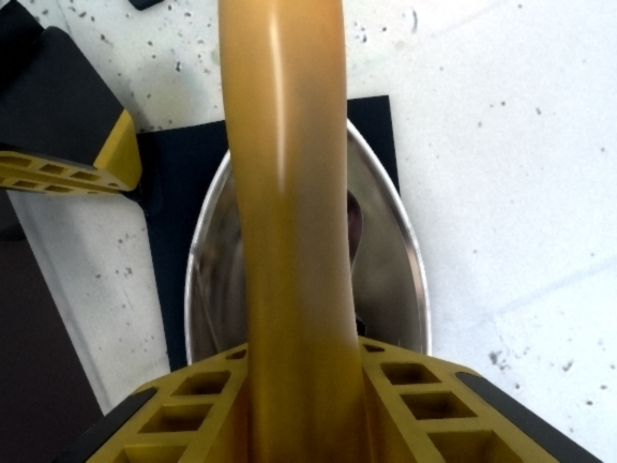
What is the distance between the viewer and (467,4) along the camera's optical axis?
0.16 m

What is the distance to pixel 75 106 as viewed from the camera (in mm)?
102

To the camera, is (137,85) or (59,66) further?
(137,85)

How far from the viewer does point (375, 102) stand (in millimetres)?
159

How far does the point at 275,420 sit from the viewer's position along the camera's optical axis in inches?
1.88

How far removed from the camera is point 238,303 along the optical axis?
0.12 m

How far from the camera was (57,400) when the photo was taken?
935 mm

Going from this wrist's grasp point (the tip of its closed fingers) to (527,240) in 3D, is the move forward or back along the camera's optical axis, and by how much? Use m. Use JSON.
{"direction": "forward", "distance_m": 0.075}

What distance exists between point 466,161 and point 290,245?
0.16 m

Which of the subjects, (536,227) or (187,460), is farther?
(536,227)

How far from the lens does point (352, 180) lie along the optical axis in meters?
0.13

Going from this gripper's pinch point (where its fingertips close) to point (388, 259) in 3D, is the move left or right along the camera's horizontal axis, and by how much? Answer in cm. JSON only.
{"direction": "right", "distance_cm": 4.1}

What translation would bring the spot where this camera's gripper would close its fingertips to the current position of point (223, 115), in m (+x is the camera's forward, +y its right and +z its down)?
(0.070, -0.054, -0.117)

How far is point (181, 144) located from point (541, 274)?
242mm

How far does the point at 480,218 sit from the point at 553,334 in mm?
87

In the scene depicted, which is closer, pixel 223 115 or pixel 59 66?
pixel 59 66

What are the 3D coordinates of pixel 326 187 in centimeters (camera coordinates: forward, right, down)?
(5.2, 0.3, -0.9)

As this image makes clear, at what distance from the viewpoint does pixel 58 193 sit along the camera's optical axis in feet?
0.44

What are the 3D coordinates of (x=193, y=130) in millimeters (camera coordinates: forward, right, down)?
(157, -74, -64)

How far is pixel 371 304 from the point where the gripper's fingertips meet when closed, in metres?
0.04

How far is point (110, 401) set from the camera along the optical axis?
0.16m

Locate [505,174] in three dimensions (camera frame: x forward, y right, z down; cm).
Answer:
(16.3, 12.3, -3.6)

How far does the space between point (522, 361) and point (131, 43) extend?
1.057ft

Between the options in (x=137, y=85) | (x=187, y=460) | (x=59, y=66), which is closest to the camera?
(x=187, y=460)

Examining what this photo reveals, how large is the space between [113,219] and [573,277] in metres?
0.30

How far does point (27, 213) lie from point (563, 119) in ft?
1.14

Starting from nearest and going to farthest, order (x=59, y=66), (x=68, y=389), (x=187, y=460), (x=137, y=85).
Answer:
1. (x=187, y=460)
2. (x=59, y=66)
3. (x=137, y=85)
4. (x=68, y=389)
